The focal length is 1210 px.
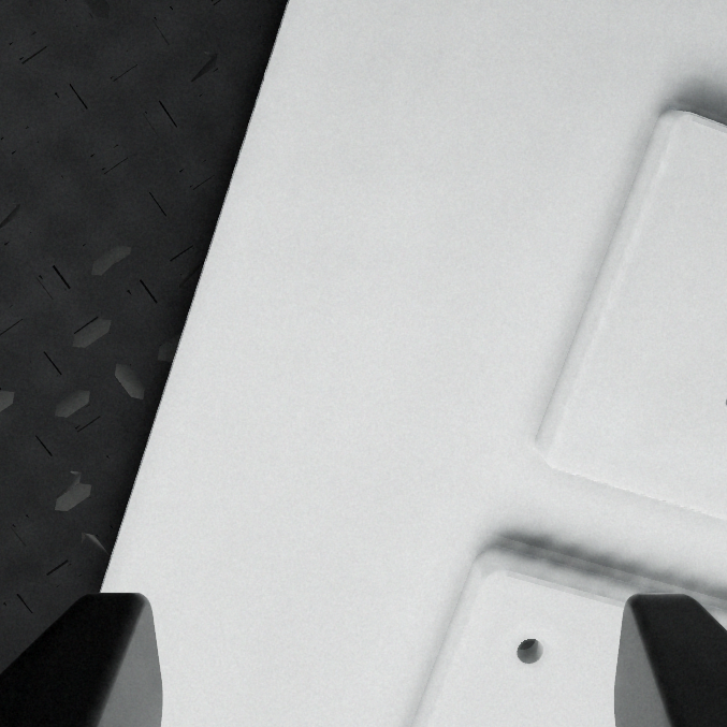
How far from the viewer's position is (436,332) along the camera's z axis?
16.3 cm

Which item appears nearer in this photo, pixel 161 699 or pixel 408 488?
pixel 161 699

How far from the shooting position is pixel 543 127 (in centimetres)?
15.8

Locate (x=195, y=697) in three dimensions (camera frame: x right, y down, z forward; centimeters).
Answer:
(-2.4, 4.7, 17.2)

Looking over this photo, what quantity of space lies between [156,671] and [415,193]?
0.09 metres

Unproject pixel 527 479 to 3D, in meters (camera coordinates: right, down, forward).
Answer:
(0.023, 0.016, 0.170)

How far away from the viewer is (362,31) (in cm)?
15.3

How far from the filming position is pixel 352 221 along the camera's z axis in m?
0.16

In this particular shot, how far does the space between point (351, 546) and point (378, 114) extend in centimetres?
6.0

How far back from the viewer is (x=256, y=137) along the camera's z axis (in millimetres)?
154

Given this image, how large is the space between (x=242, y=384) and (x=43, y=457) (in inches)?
1.21

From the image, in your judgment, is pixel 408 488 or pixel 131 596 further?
pixel 408 488

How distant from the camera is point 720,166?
0.15 meters

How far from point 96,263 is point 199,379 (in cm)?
2.1

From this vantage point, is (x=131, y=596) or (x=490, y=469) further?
(x=490, y=469)

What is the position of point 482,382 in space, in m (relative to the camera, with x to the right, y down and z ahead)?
(0.016, 0.003, 0.166)

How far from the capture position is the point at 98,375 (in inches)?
6.57

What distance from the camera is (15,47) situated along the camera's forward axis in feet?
0.51

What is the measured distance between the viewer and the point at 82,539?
0.17 meters

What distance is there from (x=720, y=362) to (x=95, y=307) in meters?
0.09
